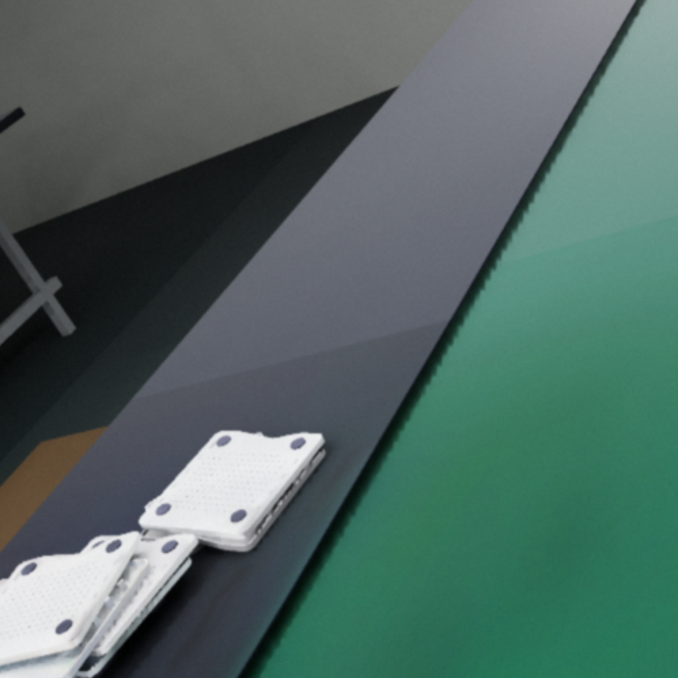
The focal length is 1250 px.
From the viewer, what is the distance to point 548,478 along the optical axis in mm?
732

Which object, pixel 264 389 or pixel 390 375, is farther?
pixel 264 389

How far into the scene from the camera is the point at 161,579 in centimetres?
78.3

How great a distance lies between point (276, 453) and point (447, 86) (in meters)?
0.806

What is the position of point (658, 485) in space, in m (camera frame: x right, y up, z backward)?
(0.173, -0.080, -0.674)

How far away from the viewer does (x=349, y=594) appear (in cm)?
73.5

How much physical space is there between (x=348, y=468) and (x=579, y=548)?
21.7cm

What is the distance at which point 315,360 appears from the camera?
1.023 metres

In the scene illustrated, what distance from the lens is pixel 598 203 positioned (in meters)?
1.039

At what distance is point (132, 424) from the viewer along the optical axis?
110.7 cm

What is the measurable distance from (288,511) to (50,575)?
16.0cm

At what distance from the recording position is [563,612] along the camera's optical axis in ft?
2.054

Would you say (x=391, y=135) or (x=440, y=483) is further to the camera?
(x=391, y=135)

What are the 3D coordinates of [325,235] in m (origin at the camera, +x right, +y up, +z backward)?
(-0.014, 0.107, -1.289)

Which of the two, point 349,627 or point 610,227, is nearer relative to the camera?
point 349,627

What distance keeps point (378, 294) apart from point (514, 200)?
0.151m

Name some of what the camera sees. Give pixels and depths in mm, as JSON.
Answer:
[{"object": "white perforated cover", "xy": [233, 484], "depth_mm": 863}]

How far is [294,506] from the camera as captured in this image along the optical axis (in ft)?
2.735
